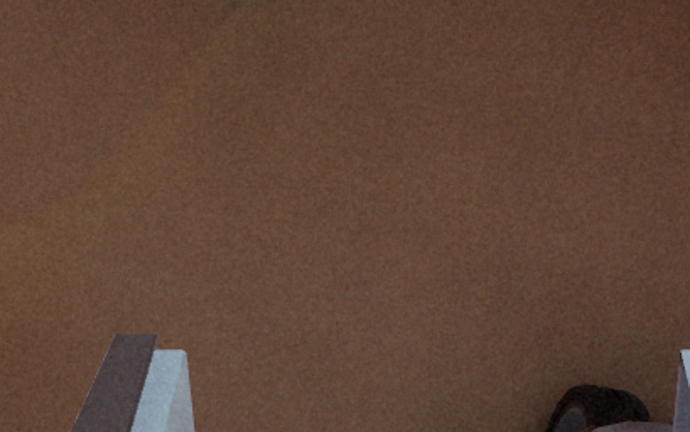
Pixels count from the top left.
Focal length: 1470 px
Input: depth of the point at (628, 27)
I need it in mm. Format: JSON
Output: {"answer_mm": 1133}
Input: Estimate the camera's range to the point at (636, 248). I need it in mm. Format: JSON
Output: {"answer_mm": 1151}
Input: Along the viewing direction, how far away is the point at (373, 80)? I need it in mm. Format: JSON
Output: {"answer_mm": 1119}
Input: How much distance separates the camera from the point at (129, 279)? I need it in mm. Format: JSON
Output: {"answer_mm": 1117}
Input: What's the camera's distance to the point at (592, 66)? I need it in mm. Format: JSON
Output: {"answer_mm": 1133}
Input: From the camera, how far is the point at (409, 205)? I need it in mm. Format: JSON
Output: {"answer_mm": 1131}
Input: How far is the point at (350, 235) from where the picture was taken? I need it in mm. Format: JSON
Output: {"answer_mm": 1129}
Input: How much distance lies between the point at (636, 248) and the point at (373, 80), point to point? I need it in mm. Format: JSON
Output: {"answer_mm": 248}
